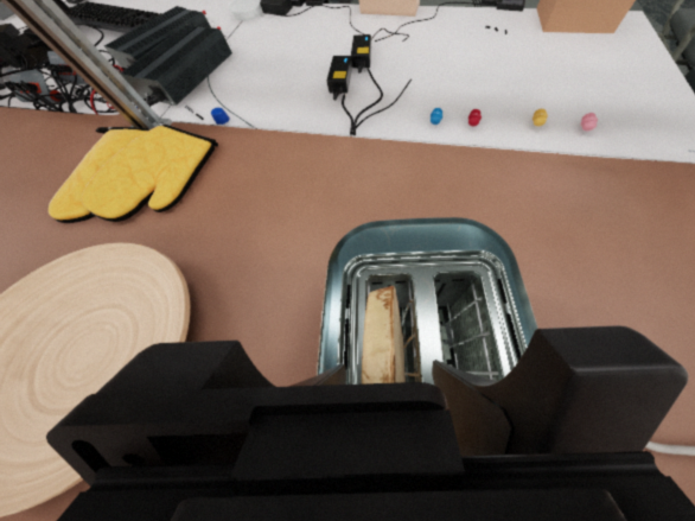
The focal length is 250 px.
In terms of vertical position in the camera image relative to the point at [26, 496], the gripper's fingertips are further up.
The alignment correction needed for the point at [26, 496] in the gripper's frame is 35 centimetres left and 20 centimetres down.
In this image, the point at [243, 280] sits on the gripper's left.
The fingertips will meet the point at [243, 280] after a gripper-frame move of 21 centimetres left, 9 centimetres down and 22 centimetres forward.
